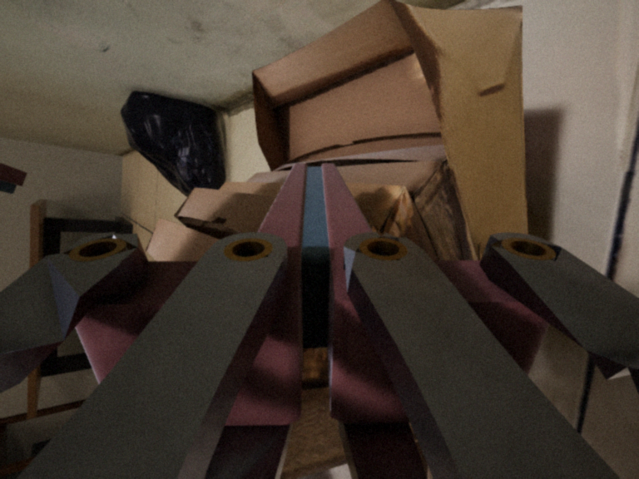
Which one is less deep in the scene, the surface at (90, 86) or the surface at (33, 39)?

The surface at (33, 39).

Where along the depth axis is the surface at (32, 85), counting from the camera?

60.0 centimetres.

Distance of the black plastic bag at (158, 130) from the lens?

56.0 centimetres.

Quick check: how far is the black plastic bag at (158, 130) from the surface at (531, 446)?

64.5 centimetres.

Tell me the distance from the camera to the surface at (349, 478).

34.1 centimetres.

Work out whether the surface at (531, 446) or the surface at (350, 35) is the more distant one.

The surface at (350, 35).

What depth would a depth sensor at the camera report for the surface at (298, 212)?

6.5 centimetres.

